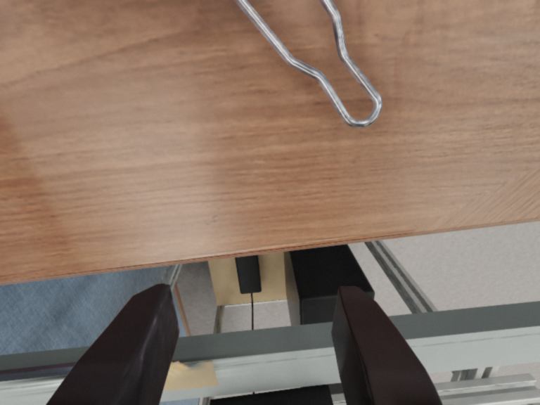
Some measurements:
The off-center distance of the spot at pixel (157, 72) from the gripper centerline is 40 mm to the left.
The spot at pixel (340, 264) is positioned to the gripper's right.
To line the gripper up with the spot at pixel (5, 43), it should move 94 mm to the left and 83 mm up.
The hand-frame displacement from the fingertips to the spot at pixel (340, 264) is 132 mm to the right, 245 mm down and 308 mm forward.
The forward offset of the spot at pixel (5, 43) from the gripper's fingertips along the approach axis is 50 mm.
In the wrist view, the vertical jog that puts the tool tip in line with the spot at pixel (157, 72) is 73 mm up.
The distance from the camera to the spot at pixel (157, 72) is 107 mm.
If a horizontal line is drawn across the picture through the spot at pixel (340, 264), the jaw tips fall below it.
